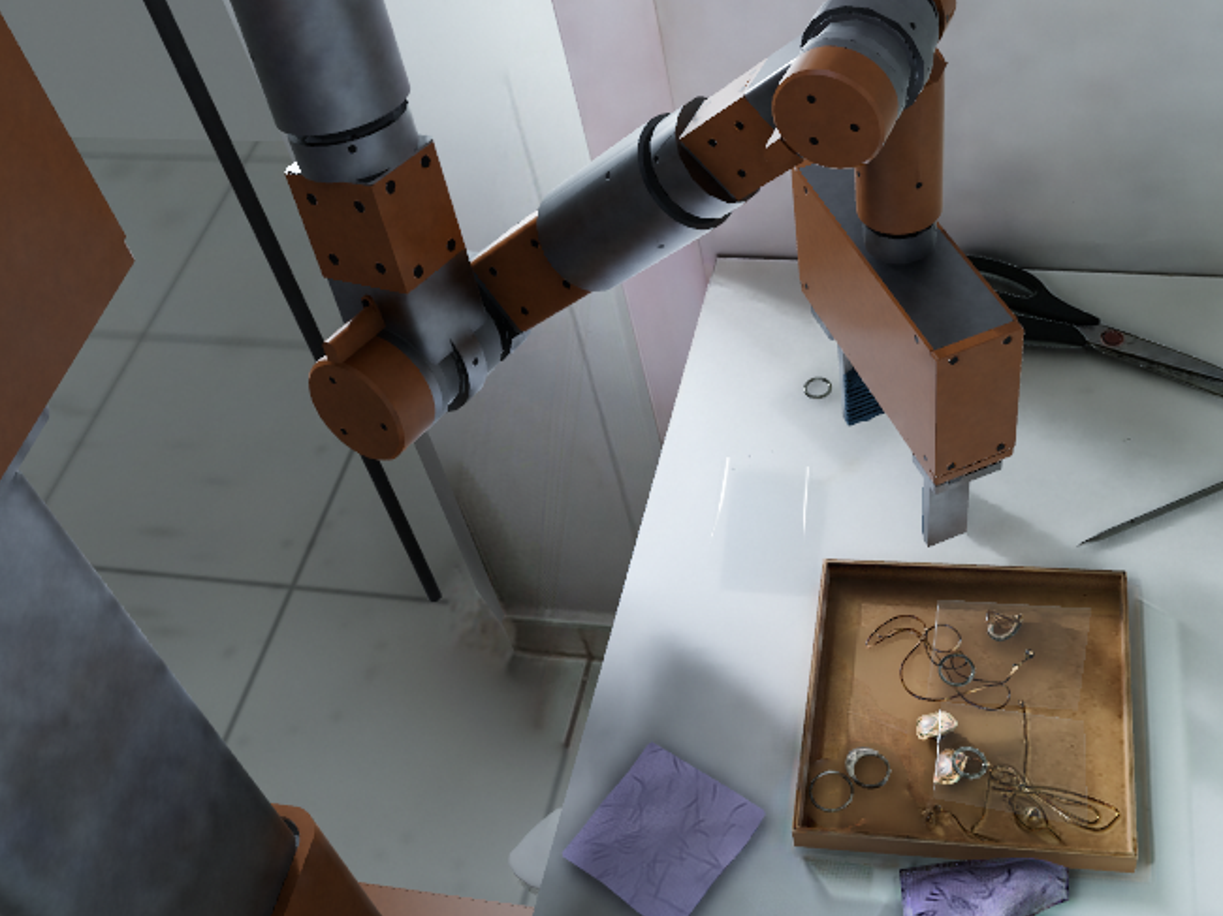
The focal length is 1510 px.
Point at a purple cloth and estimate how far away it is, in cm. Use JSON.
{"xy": [665, 819], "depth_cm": 75.9}
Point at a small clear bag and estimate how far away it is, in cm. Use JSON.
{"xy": [766, 544], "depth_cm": 85.8}
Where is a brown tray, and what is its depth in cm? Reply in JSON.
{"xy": [851, 608], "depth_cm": 82.7}
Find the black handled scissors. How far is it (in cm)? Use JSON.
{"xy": [1041, 311], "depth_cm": 93.9}
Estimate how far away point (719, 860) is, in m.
0.74
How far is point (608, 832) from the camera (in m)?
0.76
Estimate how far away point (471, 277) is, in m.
0.78
